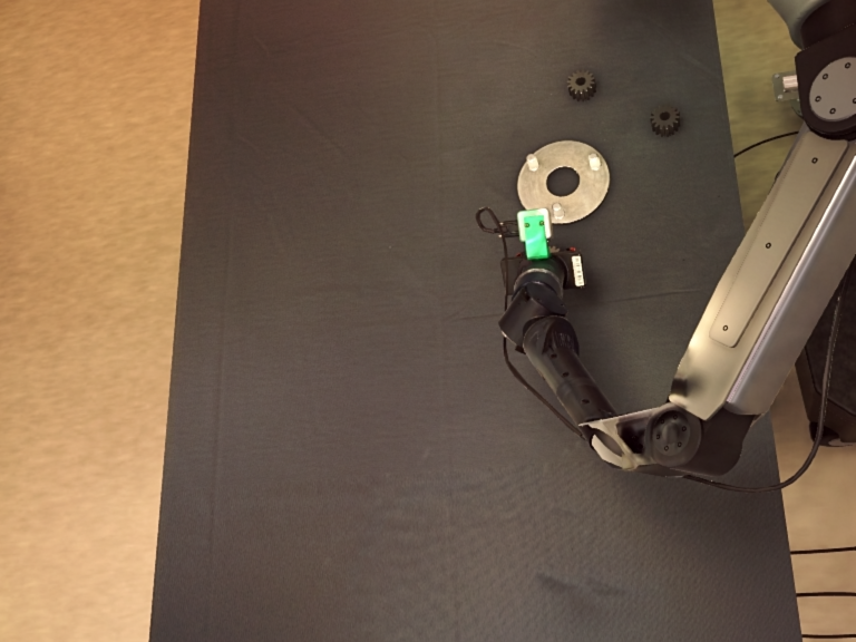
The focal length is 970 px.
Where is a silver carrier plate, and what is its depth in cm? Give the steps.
Location: (595, 185)
Opposite edges: (517, 182), (609, 182)
Size in pixels = 609 - 517 = 92 px
True size ~ 13.9 cm
Depth = focal length * true size / size in pixels = 970 * 13.9 / 92 = 146.6 cm
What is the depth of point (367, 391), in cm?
143.6
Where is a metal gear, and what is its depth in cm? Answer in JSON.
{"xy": [584, 84], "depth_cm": 148.0}
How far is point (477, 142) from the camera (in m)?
1.528
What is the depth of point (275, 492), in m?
1.423
